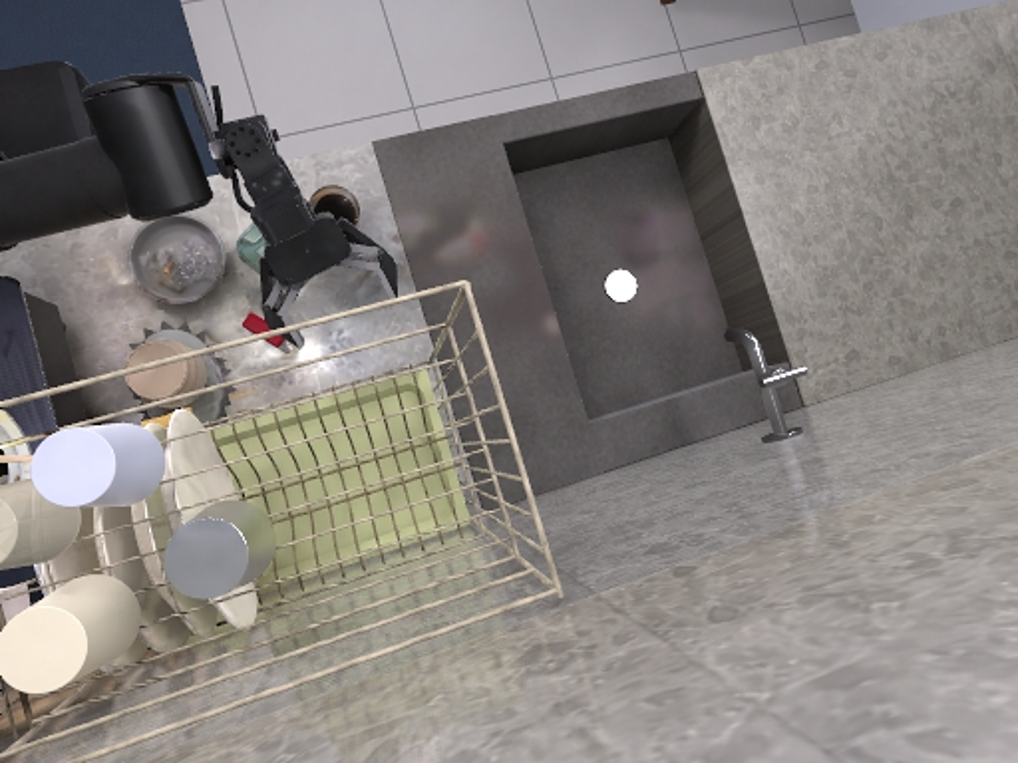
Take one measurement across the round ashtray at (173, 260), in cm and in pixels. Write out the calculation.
Physical size ≈ 13.0 cm
Opposite edges: (129, 271), (224, 248)
Apparent size = √((224 − 129)² + (271 − 248)²) = 98 px
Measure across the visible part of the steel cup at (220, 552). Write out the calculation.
Physical size ≈ 6.2 cm
Opposite edges: (200, 512), (238, 587)
Apparent size = √((238 − 200)² + (587 − 512)²) = 84 px
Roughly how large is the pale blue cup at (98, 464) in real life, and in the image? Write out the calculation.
Physical size ≈ 10.0 cm
Opposite edges: (30, 464), (165, 464)
Apparent size = 165 − 30 = 135 px
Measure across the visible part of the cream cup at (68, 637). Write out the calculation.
Physical size ≈ 6.2 cm
Opposite edges: (46, 596), (88, 673)
Apparent size = √((88 − 46)² + (673 − 596)²) = 88 px
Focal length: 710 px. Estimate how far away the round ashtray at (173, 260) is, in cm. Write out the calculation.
Depth = focal length × physical size / apparent size = 710 × 13.0 / 98 = 94.2 cm
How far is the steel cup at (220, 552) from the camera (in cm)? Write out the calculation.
Depth = focal length × physical size / apparent size = 710 × 6.2 / 84 = 52.4 cm
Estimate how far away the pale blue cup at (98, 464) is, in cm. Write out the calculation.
Depth = focal length × physical size / apparent size = 710 × 10.0 / 135 = 52.6 cm
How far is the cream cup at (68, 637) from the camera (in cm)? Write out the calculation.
Depth = focal length × physical size / apparent size = 710 × 6.2 / 88 = 50.0 cm
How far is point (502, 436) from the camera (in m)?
1.09
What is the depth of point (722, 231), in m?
1.26
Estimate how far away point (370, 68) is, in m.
1.91
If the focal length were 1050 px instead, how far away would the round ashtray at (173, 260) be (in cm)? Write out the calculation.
Depth = focal length × physical size / apparent size = 1050 × 13.0 / 98 = 139.3 cm
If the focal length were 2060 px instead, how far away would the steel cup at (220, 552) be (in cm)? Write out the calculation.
Depth = focal length × physical size / apparent size = 2060 × 6.2 / 84 = 152.0 cm
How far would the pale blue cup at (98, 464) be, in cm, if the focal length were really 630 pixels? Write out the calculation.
Depth = focal length × physical size / apparent size = 630 × 10.0 / 135 = 46.7 cm
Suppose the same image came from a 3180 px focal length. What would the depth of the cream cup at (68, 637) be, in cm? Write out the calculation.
Depth = focal length × physical size / apparent size = 3180 × 6.2 / 88 = 224.0 cm
